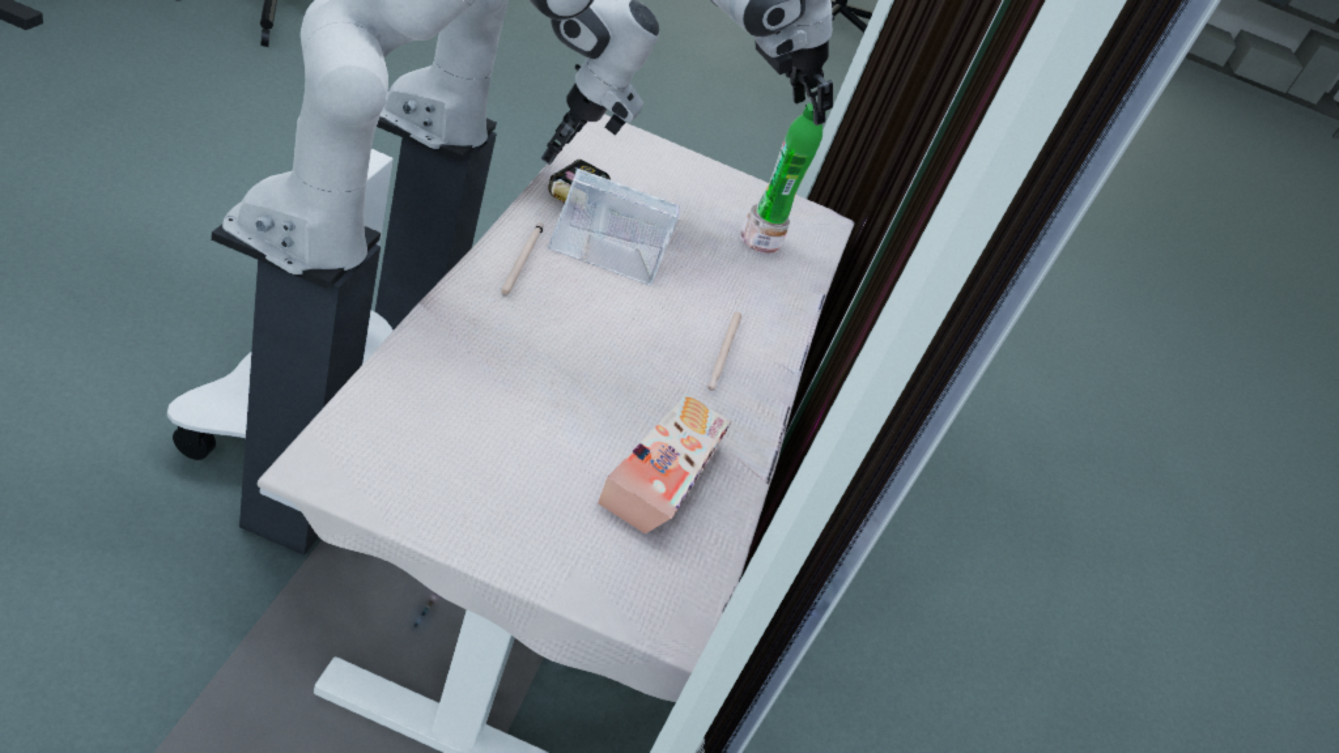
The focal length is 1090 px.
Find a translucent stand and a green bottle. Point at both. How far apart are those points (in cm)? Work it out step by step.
Translucent stand: pixel (607, 239), depth ≈ 196.2 cm
Green bottle: pixel (806, 135), depth ≈ 202.3 cm
Difference in the image plane ≈ 41.6 cm
Depth difference = 202.3 - 196.2 = 6.1 cm
Straight-line distance = √(difference in the image plane² + depth difference²) = √(41.6² + 6.1²) = 42.0 cm
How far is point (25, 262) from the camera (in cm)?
251.3
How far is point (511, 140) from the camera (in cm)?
357.2
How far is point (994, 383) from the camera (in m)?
3.33
